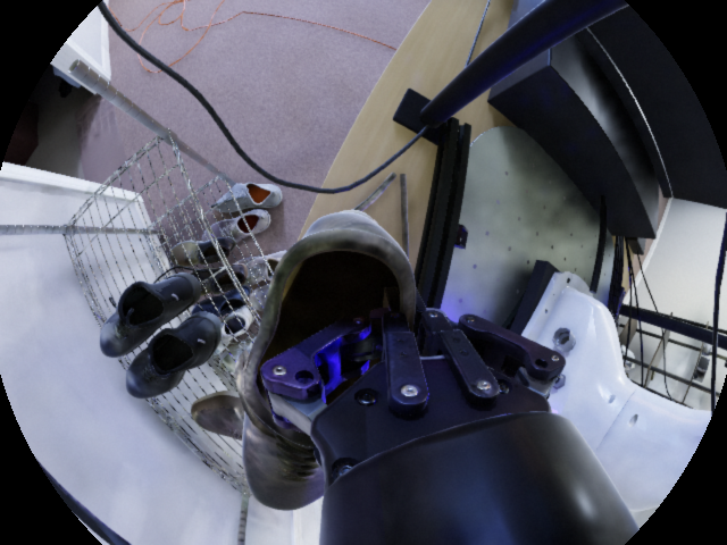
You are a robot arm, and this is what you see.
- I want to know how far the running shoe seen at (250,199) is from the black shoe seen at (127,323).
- 665 mm
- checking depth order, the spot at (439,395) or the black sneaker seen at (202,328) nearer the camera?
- the spot at (439,395)
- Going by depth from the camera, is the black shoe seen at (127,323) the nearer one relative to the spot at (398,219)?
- no
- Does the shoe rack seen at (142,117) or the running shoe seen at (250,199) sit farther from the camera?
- the running shoe
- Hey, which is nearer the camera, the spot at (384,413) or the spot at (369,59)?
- the spot at (384,413)
